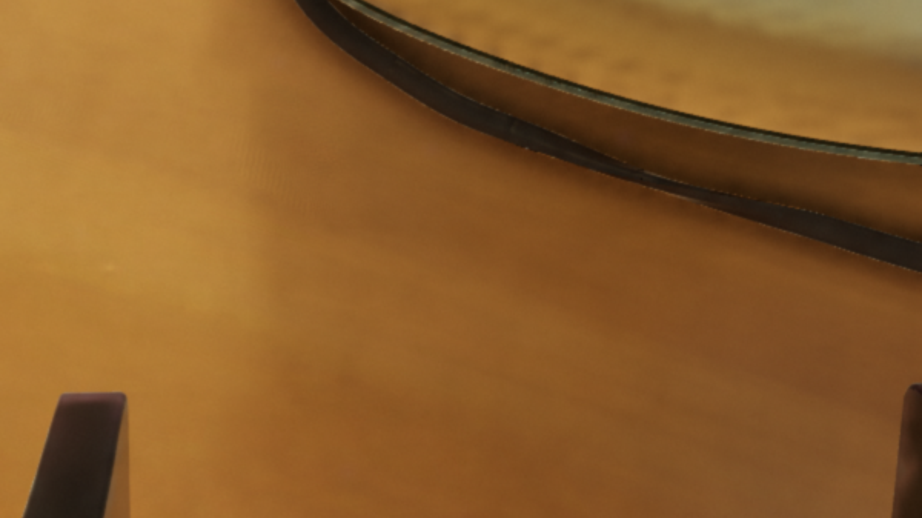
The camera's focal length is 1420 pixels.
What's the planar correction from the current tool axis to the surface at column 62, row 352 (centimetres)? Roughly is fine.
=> Left: 8cm / down: 9cm.
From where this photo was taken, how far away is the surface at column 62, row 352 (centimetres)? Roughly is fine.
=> 40cm.
